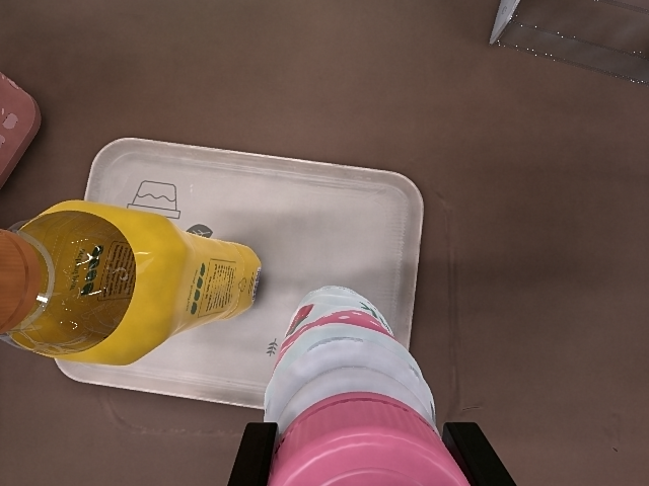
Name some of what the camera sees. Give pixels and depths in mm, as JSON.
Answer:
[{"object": "yellow drink bottle", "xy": [104, 282], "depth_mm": 100}]

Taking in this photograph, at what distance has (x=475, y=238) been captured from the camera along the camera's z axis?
28.7 centimetres

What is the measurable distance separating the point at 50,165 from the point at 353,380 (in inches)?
14.52

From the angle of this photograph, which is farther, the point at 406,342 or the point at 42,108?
the point at 42,108

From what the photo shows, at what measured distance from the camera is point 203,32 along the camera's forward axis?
31.2cm

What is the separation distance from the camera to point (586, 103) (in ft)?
0.98

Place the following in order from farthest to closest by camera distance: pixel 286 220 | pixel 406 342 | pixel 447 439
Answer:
pixel 286 220
pixel 406 342
pixel 447 439

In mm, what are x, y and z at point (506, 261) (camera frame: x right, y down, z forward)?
(167, 17, 285)

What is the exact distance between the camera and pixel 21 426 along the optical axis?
0.27 metres

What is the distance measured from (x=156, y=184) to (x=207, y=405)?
207mm

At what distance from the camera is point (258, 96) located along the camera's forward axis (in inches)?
11.98

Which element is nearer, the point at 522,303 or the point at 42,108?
the point at 522,303

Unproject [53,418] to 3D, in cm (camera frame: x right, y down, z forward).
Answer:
(-24.0, 15.6, 27.4)

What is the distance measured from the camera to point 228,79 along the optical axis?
306mm

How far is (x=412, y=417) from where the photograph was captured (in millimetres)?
61

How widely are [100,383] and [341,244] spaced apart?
23.8 centimetres

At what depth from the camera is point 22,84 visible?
0.31 meters

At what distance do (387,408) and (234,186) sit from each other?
0.26 meters
